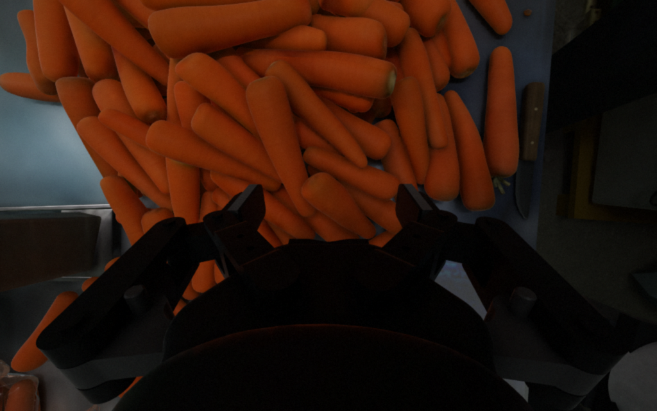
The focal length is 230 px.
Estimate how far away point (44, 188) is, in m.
0.471
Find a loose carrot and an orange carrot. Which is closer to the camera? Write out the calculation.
Loose carrot: pixel (502, 157), depth ≈ 32.3 cm
Orange carrot: pixel (341, 64), depth ≈ 27.0 cm
Compare the depths: 27.0 < 32.3
Closer to the camera: orange carrot
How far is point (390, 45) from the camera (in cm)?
31.4
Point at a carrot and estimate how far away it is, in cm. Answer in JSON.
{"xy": [181, 147], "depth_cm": 28.3}
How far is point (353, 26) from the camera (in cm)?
27.6
